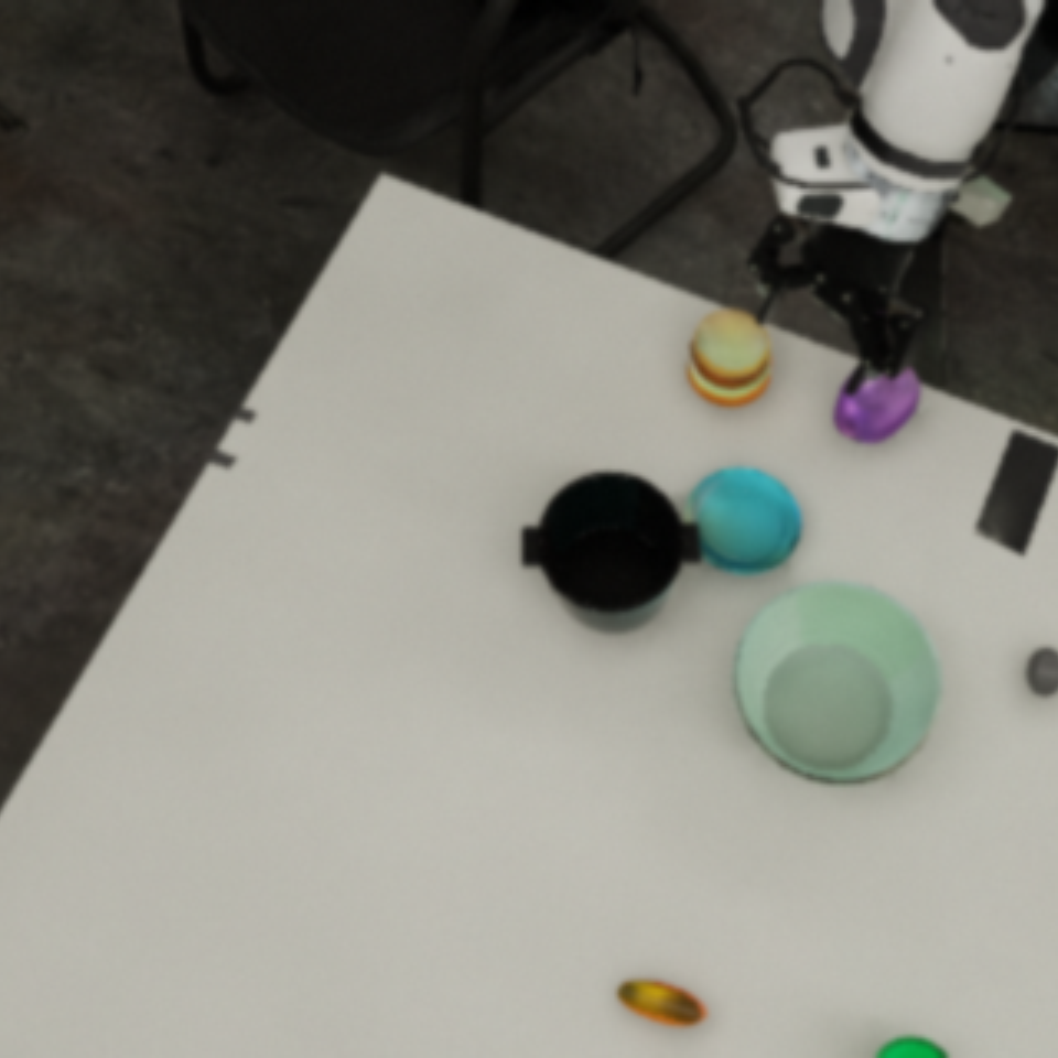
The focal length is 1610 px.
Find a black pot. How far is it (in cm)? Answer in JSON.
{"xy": [623, 553], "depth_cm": 133.0}
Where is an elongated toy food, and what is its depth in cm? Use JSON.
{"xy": [672, 1000], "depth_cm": 118.5}
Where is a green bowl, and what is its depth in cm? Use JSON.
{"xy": [844, 686], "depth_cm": 129.9}
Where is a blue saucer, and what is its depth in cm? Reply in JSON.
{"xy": [752, 527], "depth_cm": 134.4}
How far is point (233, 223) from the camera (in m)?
2.331
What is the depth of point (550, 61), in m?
1.868
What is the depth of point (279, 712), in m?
1.270
